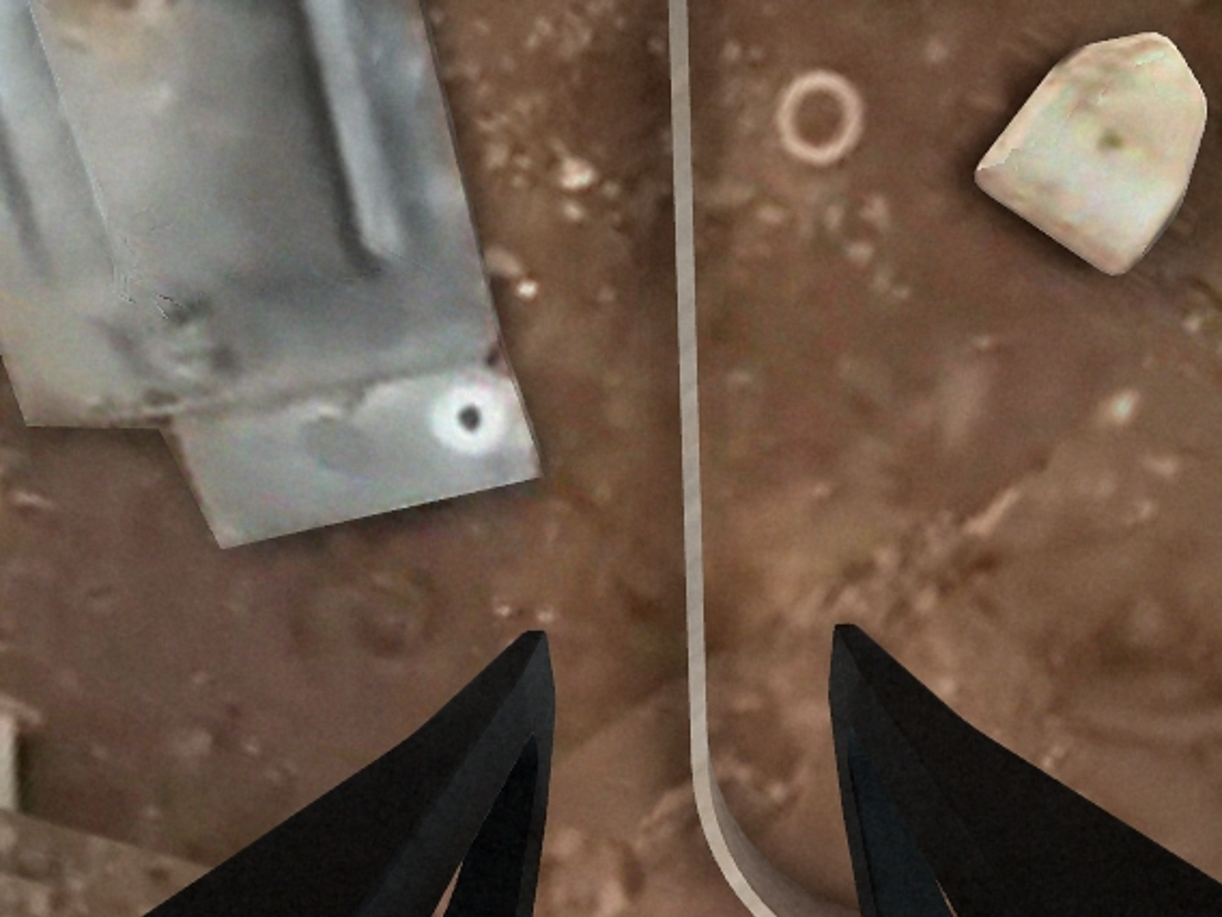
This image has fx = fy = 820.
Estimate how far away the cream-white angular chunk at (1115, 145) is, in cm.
15.0
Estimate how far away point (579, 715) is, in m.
0.175
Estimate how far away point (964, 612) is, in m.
0.171
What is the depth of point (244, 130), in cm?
13.8
